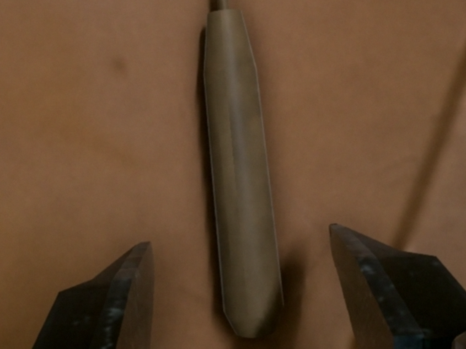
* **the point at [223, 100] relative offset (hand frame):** left 0.4 cm; up 3.4 cm; forward 1.1 cm
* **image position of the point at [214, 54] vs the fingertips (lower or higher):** higher
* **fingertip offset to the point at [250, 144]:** right 0.3 cm; up 2.3 cm; forward 0.9 cm
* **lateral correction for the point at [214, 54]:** left 0.6 cm
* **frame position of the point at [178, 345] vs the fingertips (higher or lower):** lower
